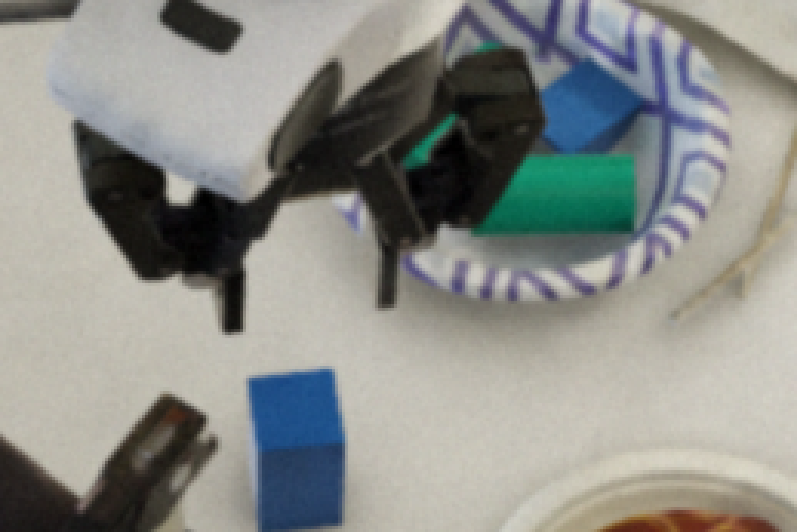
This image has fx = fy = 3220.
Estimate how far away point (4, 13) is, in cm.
87.1
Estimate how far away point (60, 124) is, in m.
1.202
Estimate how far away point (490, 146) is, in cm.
95.5
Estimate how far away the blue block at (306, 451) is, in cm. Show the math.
Physical span ≈ 3.1 cm
Endpoints: (249, 453), (344, 450)
Span in pixels = √((344 − 249)² + (453 − 450)²) = 95 px
Depth = focal length × physical span ÷ span in pixels = 3220 × 3.1 ÷ 95 = 105.1 cm
